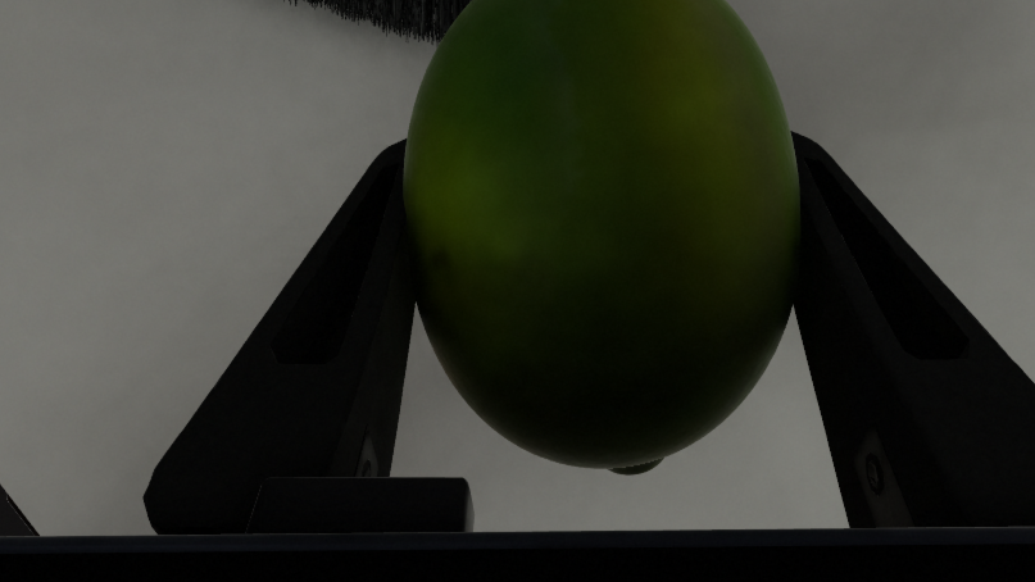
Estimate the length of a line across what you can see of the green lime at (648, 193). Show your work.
True size: about 5.5 cm
Endpoints: (406, 217), (798, 179)
Size in the image = sqrt((798 - 406)^2 + (217 - 179)^2) = 394 px
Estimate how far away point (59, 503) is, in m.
0.254
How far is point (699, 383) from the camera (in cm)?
9.3
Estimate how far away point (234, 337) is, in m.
0.248
